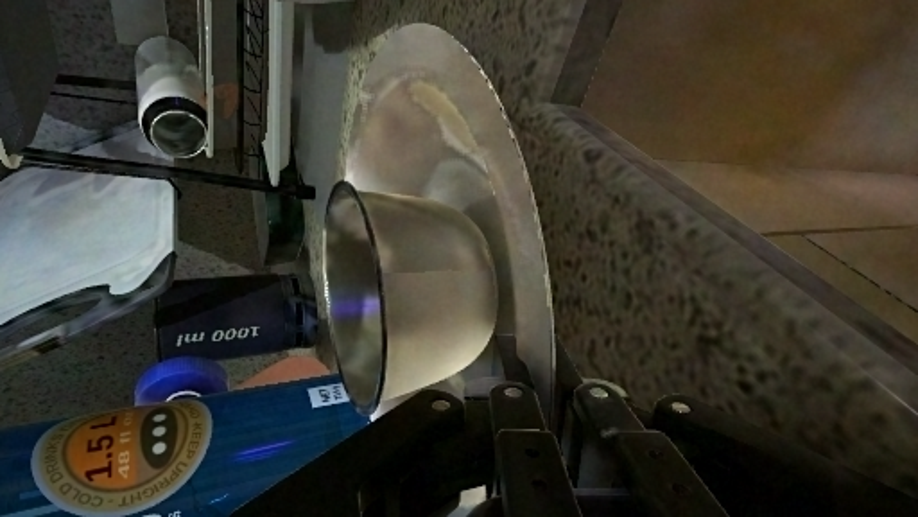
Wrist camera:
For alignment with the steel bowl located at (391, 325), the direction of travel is left.
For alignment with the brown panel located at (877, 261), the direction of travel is right.
